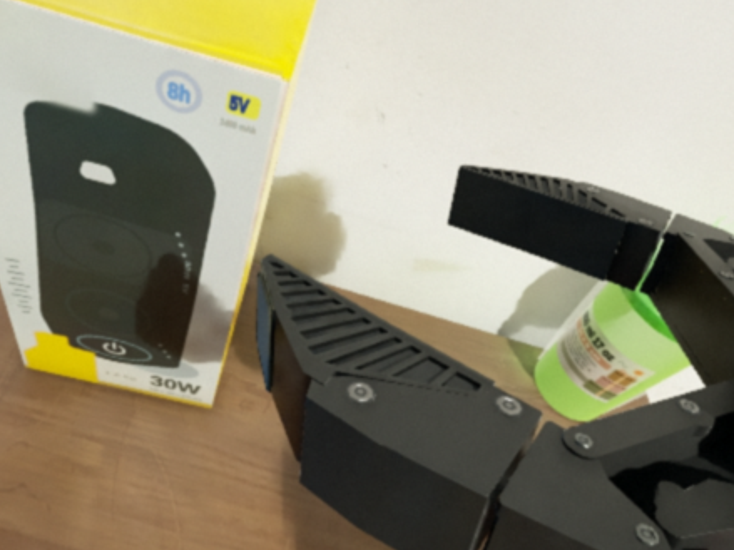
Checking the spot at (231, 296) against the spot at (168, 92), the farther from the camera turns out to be the spot at (231, 296).
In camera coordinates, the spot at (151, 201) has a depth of 216 mm.
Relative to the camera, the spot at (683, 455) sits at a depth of 109 mm.
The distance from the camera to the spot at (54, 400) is 329 mm.
